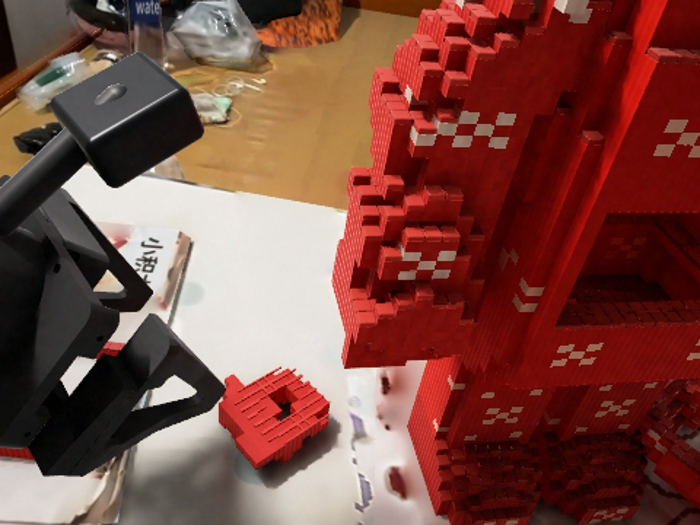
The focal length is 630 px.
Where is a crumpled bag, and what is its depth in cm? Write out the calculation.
Location: (209, 28)
Endpoints: (170, 31), (256, 31)
Apparent span = 256 − 170 = 86 px
Real span ≈ 23.4 cm
Depth = focal length × real span / apparent span = 630 × 23.4 / 86 = 171.4 cm
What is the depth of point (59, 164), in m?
0.22
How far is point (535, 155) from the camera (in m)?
0.24
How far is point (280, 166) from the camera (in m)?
1.28
